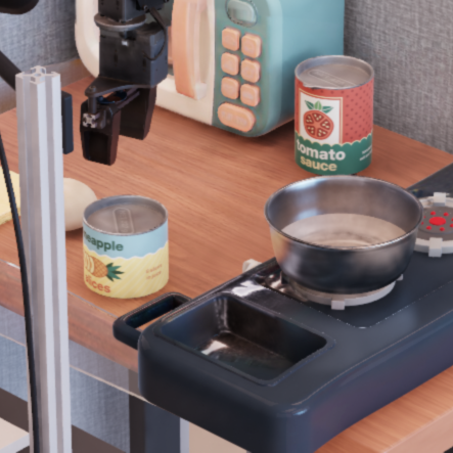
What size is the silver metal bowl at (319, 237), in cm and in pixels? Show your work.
True span ≈ 10.7 cm
Opposite edges: (270, 234), (417, 234)
Span in the image = 417 - 270 = 147 px
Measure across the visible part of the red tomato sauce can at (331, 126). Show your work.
True span ≈ 6.4 cm
Opposite edges: (294, 126), (372, 126)
Span in the image = 372 - 294 = 78 px
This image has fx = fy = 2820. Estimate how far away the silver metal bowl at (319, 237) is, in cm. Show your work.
Distance from the camera = focal length · true span / span in the image = 2820 · 10.7 / 147 = 205.3 cm
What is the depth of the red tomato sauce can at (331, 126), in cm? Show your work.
Distance from the camera = focal length · true span / span in the image = 2820 · 6.4 / 78 = 231.4 cm
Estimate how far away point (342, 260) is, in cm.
203.2
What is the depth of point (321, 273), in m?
2.04
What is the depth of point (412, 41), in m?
2.38
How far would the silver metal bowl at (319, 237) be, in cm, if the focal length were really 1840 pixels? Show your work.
Distance from the camera = focal length · true span / span in the image = 1840 · 10.7 / 147 = 133.9 cm
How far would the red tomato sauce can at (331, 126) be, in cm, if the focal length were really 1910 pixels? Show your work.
Distance from the camera = focal length · true span / span in the image = 1910 · 6.4 / 78 = 156.7 cm
